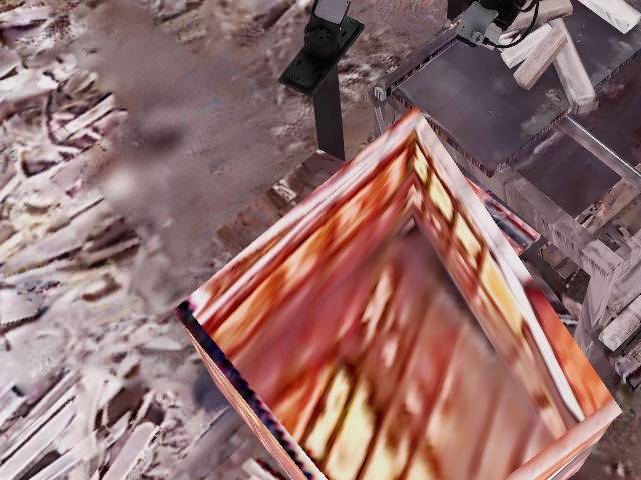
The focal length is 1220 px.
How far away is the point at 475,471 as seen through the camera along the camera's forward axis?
230.0cm

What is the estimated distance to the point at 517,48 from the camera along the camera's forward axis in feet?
8.177

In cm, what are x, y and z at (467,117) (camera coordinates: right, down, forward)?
(29.6, -24.7, 245.8)

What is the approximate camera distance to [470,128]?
8.020 ft

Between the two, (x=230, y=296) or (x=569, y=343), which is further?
(x=230, y=296)

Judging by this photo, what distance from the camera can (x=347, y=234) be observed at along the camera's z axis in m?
2.403

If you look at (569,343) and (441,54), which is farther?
(441,54)

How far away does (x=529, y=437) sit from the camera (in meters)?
2.327

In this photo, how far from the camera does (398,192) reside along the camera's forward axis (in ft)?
8.048

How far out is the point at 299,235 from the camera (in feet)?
7.446

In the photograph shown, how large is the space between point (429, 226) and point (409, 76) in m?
0.314

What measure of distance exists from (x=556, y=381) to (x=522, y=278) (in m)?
0.198

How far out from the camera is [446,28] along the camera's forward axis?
8.641 ft

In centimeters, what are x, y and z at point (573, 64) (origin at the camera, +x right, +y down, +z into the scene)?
(51.2, -35.6, 246.8)

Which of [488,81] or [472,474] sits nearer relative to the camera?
[472,474]

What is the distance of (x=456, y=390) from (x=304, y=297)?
35.0 cm

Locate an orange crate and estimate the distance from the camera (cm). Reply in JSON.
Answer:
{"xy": [301, 330], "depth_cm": 246.8}

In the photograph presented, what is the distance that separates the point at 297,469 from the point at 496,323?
51.5 centimetres
